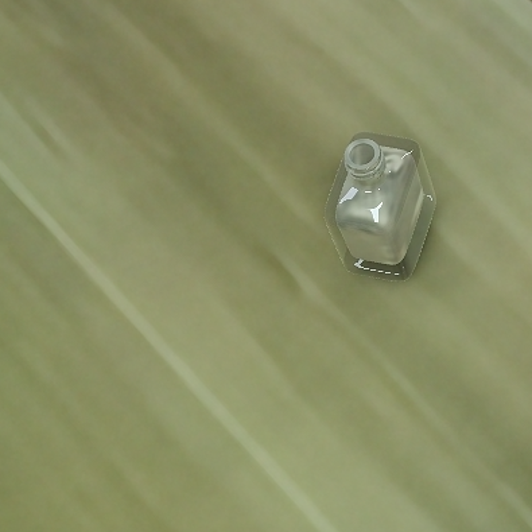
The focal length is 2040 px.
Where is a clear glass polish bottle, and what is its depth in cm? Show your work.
Position in the image: (384, 240)
Edge pixels: (357, 274), (403, 137)
Size in the image = sqrt((403 - 357)^2 + (274 - 137)^2) = 145 px
Real size: about 4.7 cm
Distance = focal length * real size / size in the image = 2040 * 4.7 / 145 = 66.1 cm
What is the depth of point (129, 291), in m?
0.654
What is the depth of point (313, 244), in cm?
65.3
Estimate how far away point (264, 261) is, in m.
0.653
